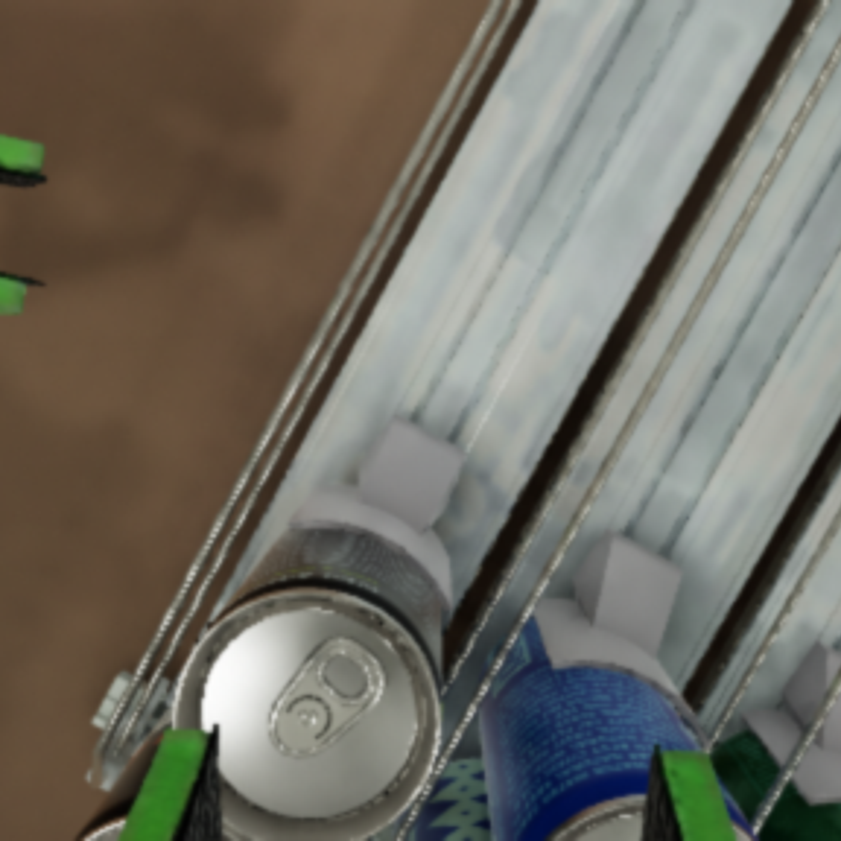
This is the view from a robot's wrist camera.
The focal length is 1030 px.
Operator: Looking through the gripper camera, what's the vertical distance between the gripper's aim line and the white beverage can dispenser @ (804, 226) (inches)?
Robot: up by 2.4
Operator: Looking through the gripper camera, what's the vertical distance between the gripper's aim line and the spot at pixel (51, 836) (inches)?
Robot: down by 5.1
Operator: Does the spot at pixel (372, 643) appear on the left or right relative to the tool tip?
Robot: left
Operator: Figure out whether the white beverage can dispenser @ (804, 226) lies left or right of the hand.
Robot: right
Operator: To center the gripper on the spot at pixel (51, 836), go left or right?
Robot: left
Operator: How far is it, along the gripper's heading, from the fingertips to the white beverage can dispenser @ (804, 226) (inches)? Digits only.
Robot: 7.1
